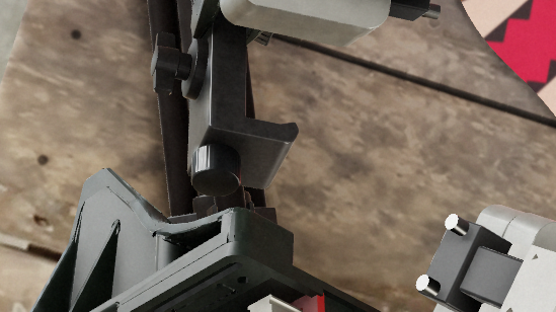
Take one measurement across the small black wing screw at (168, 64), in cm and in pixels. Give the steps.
True size ≈ 1.5 cm
Edge pixels: (152, 61), (191, 68)
Size in the image = sqrt((191 - 152)^2 + (68 - 61)^2) = 40 px
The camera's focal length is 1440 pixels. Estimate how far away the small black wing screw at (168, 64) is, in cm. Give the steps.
Depth = focal length * true size / size in the image = 1440 * 1.5 / 40 = 54.0 cm
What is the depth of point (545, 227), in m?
0.361
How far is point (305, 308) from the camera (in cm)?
38.0
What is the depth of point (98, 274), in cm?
43.4
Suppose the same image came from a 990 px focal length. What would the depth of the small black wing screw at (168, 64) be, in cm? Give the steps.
Depth = focal length * true size / size in the image = 990 * 1.5 / 40 = 37.1 cm
